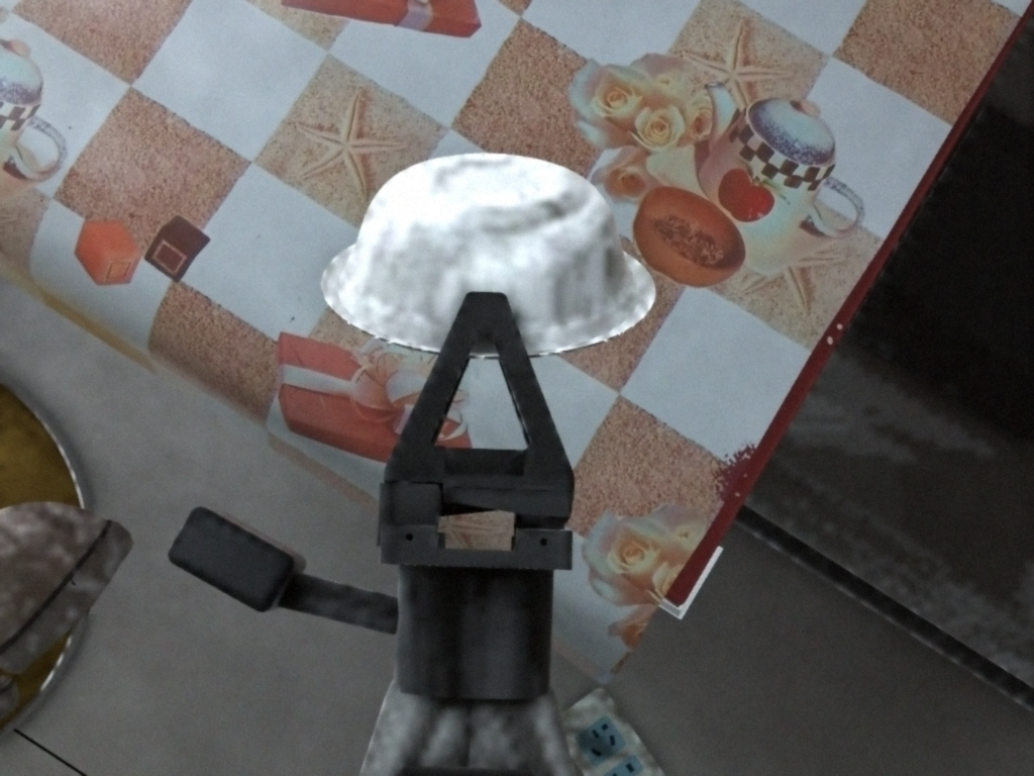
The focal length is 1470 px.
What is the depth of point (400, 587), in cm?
52.9
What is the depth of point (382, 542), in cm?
49.1
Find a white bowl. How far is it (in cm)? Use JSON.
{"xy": [554, 282], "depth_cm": 55.3}
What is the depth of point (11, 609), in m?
0.901
